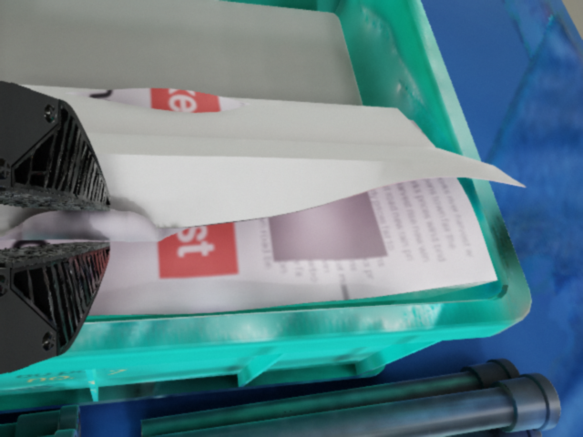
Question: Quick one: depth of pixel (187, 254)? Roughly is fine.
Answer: 25 centimetres

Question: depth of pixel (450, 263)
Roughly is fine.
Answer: 27 centimetres

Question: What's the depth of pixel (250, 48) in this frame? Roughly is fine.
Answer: 37 centimetres

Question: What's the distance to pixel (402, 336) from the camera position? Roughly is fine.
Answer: 25 centimetres

